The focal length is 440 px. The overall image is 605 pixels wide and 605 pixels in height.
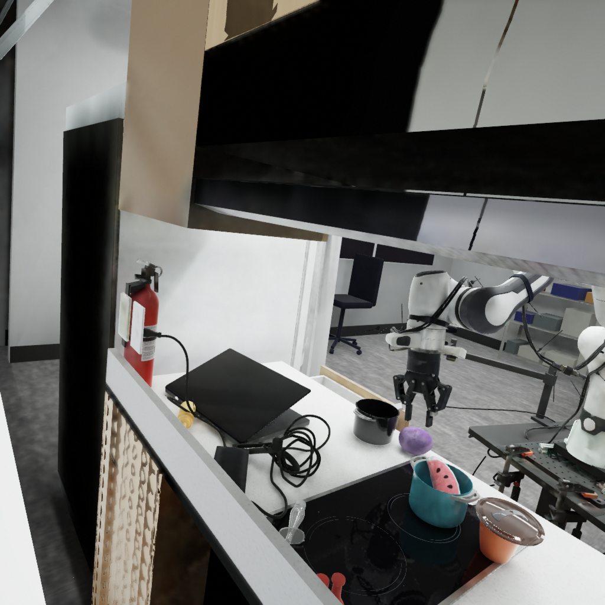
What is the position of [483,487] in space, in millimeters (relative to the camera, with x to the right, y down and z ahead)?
(417, 427, 1008)

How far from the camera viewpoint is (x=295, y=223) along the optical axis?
591 millimetres

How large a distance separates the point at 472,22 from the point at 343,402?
3.726 ft

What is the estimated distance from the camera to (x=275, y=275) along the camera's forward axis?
5.346ft

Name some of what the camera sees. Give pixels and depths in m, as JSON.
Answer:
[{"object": "transparent pot lid", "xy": [493, 514], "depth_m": 0.763}, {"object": "purple eggplant plush", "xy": [413, 439], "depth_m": 1.090}, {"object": "teal pot", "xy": [422, 499], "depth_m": 0.841}]

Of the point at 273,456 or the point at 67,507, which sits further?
the point at 67,507

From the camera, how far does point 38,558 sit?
5.510ft

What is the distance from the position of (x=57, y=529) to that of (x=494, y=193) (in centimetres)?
207.2

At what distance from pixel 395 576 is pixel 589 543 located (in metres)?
2.20

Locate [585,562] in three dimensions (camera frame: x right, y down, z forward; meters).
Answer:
(0.526, 0.483, 0.813)

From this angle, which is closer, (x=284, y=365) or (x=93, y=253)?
(x=93, y=253)

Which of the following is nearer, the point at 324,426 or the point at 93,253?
the point at 324,426

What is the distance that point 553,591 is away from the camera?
730 millimetres

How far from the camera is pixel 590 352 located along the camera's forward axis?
129.1cm

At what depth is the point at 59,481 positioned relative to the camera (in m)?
2.12

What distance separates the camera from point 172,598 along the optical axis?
1.03 meters

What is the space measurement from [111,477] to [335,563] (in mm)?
806

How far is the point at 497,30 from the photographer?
1.160ft
